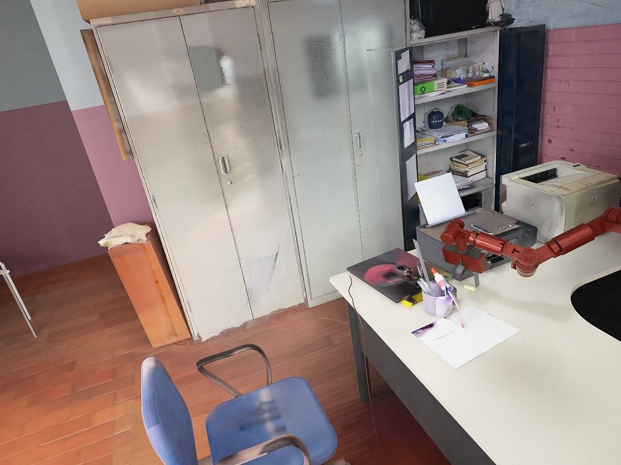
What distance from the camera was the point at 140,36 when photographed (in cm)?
219.3

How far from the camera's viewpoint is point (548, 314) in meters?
1.570

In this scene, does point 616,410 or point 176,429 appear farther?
point 176,429

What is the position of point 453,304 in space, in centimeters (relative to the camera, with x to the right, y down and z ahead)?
(56.3, 28.3, 168.6)

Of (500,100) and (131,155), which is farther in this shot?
(500,100)

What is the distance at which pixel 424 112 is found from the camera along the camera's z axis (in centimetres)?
337.7

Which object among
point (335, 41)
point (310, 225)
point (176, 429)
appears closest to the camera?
point (176, 429)

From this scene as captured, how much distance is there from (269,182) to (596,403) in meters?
2.005

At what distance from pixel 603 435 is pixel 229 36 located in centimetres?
233.6

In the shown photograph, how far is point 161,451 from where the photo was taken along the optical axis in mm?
1290

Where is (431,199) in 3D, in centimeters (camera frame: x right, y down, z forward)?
(58.2, -15.8, 207.1)

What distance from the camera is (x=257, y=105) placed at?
2.513 m

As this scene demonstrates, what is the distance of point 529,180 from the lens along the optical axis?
215.9 centimetres

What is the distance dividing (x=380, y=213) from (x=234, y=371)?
57.11 inches

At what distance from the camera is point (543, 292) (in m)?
1.688

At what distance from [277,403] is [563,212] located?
1.477 meters

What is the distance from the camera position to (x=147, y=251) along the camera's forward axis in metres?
2.703

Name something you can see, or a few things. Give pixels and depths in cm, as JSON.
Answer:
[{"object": "blue chair", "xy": [268, 414], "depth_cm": 171.7}, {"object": "white sheets", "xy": [475, 338], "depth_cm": 150.6}]
